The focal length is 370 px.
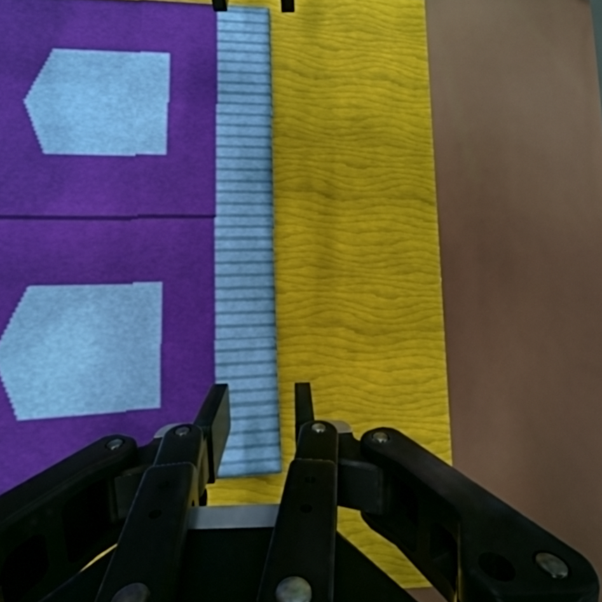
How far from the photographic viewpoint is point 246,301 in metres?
0.201

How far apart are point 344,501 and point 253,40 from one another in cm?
25.3

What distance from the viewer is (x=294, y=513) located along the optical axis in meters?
0.075

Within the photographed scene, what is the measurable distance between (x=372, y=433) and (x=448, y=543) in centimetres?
3.2

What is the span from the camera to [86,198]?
0.659 ft

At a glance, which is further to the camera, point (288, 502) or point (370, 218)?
point (370, 218)

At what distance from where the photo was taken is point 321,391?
0.203m

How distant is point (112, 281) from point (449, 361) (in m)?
0.244

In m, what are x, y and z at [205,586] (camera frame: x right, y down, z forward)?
(-0.017, 0.051, 0.066)

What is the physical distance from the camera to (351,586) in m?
0.066

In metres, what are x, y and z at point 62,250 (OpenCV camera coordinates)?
(-0.125, -0.026, 0.194)

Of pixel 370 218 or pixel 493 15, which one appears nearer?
pixel 370 218

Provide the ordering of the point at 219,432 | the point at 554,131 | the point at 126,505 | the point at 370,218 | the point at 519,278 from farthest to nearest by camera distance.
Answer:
the point at 554,131, the point at 519,278, the point at 370,218, the point at 219,432, the point at 126,505

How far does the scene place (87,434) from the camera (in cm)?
18.2

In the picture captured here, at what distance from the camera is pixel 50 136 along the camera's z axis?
0.204 metres

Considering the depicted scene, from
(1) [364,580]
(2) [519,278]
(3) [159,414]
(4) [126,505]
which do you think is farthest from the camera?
(2) [519,278]

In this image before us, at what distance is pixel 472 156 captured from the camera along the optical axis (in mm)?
323

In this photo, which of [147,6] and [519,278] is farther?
[519,278]

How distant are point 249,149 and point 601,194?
0.318m

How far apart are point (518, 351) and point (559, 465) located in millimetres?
91

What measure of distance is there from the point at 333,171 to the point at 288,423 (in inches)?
5.84

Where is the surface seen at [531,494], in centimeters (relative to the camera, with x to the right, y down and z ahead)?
(17.4, 14.7, 28.2)

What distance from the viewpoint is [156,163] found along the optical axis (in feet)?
0.684
